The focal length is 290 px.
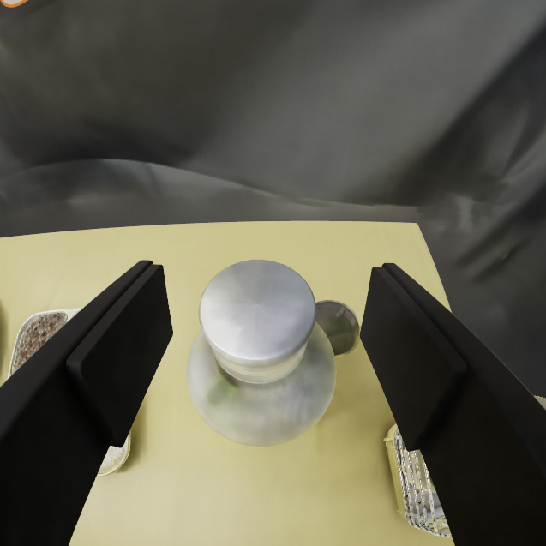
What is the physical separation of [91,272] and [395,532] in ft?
1.402

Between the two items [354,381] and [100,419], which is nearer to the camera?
[100,419]

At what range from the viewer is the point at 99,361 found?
0.039m

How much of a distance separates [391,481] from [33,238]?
555 millimetres

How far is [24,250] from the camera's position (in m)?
0.326

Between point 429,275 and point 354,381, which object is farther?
point 429,275

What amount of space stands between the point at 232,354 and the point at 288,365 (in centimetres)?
1.8

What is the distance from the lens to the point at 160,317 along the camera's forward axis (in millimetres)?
69

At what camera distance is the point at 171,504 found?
174 millimetres

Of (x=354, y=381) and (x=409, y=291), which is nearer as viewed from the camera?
(x=409, y=291)

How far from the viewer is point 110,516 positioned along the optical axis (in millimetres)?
158

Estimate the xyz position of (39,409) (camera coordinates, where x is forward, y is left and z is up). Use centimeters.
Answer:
(2.6, 3.1, -1.9)

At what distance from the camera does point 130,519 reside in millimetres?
160

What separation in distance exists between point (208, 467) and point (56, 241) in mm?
366

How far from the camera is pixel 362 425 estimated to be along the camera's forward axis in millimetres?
220

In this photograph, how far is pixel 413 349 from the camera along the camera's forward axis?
0.157 ft

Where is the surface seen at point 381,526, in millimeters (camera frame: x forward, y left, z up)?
(164, -94, -215)
